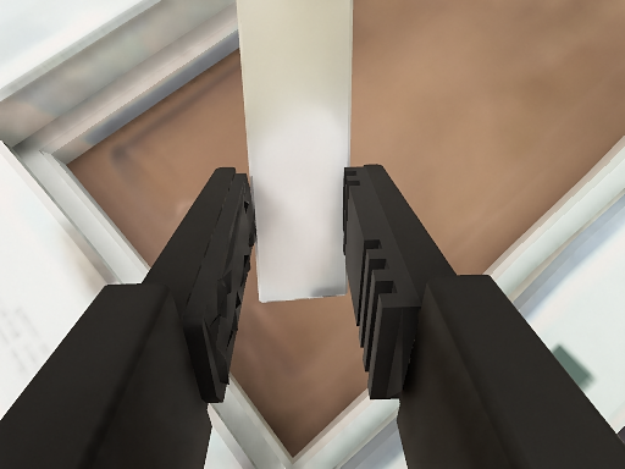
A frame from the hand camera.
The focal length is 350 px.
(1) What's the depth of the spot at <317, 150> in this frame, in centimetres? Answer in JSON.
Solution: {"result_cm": 6.5}
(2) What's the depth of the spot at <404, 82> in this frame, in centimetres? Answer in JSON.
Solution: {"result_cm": 17.0}
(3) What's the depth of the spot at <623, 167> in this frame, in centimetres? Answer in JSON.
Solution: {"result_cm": 14.3}
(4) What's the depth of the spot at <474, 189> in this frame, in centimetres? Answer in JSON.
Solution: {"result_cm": 15.7}
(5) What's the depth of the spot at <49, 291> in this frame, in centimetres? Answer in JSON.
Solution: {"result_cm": 10.5}
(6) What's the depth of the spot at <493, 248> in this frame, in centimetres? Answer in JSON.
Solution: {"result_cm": 15.0}
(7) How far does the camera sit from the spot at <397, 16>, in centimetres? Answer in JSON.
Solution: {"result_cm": 18.0}
